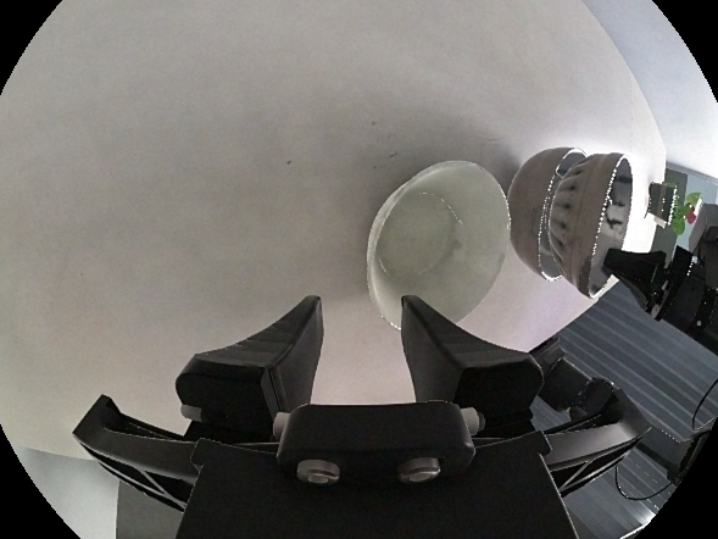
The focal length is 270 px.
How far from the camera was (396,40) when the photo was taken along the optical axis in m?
0.153

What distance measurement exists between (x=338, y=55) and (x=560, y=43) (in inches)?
13.65

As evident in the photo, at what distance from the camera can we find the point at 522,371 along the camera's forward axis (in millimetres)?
48

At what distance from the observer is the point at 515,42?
0.607 feet

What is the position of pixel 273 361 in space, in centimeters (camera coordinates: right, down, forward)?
(-1.8, 2.0, 5.5)

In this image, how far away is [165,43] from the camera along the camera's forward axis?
0.096 m

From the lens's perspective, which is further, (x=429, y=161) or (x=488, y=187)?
(x=429, y=161)

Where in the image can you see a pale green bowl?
[456, 237]

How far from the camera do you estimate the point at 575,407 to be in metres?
0.346

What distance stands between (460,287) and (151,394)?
0.306 metres

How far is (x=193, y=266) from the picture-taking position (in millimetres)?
165

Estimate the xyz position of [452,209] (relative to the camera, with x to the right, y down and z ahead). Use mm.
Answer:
(81, -52, 221)

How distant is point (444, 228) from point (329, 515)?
23.3cm

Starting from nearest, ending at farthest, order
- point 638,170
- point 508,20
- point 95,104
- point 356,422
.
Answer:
point 356,422 < point 95,104 < point 508,20 < point 638,170

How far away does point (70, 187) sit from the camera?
103 millimetres

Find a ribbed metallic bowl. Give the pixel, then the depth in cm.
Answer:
[596, 179], 14.1 cm

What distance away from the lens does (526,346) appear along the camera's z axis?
43.2 cm

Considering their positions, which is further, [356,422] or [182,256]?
[182,256]

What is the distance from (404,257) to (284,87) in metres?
0.161
